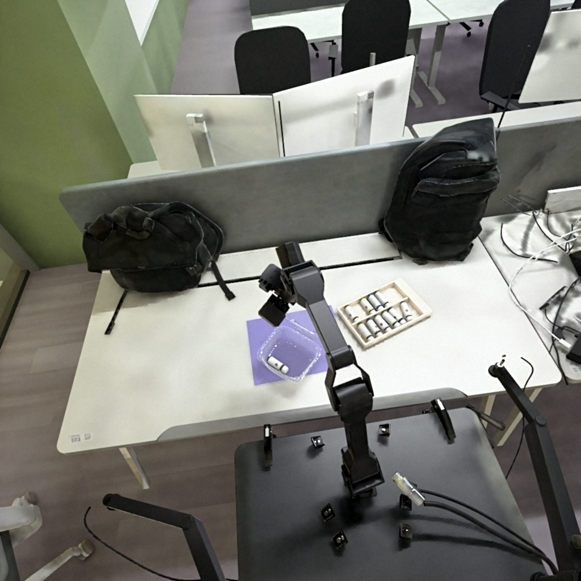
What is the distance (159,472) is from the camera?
1.809 m

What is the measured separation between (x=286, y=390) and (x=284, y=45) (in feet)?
6.767

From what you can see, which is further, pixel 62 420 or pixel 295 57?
pixel 295 57

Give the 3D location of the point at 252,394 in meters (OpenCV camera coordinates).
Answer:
(-0.123, 0.337, 1.247)

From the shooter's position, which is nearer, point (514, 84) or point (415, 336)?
point (415, 336)

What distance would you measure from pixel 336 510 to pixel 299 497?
3.94 inches

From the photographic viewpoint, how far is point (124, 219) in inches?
52.02

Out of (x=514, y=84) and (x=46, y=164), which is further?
(x=46, y=164)

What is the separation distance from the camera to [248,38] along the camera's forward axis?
2238 millimetres

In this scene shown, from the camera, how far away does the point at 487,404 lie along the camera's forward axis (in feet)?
5.085

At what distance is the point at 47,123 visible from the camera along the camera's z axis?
1.967m

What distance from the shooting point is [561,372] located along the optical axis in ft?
3.965

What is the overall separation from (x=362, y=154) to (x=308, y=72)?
1342 mm

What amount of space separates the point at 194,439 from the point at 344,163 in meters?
1.461

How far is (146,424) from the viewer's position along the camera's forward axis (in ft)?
3.986

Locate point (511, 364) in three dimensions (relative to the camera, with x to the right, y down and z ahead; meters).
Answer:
(0.713, 0.239, 1.234)

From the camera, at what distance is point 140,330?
1444mm

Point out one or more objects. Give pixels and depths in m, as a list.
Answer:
- black bag (445, 197): 1.367 m
- clear plastic container (286, 352): 1.327 m
- black backpack (148, 239): 1.335 m
